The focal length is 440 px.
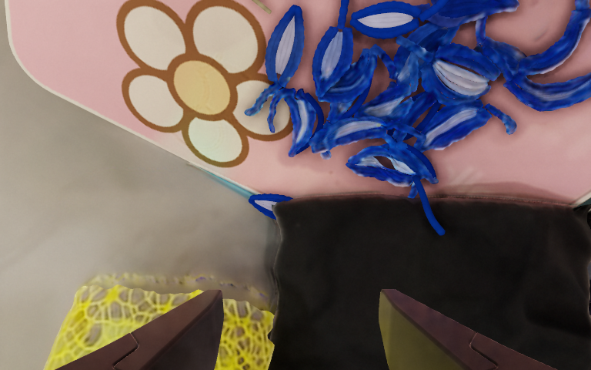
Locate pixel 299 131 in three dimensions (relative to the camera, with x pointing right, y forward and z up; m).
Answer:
(0.004, 0.409, 0.049)

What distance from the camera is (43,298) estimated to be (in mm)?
368

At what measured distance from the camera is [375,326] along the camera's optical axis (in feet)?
1.199

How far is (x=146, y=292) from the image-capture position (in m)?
0.354

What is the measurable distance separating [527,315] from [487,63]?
0.621 feet

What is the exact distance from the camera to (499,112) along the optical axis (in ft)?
1.137

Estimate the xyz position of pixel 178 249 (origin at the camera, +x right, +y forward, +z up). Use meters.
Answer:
(-0.121, 0.457, -0.066)

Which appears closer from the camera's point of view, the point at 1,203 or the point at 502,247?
the point at 502,247

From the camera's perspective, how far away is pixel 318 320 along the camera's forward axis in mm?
397

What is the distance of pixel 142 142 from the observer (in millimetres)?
505

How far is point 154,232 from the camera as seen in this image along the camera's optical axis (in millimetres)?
453

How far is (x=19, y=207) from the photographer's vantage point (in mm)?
397

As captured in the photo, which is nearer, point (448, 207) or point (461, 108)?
point (461, 108)

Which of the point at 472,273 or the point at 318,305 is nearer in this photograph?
the point at 472,273

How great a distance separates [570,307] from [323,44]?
26.9cm

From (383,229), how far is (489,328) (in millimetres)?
113

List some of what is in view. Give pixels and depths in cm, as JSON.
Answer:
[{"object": "blue petal", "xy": [487, 68], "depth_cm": 31.8}]
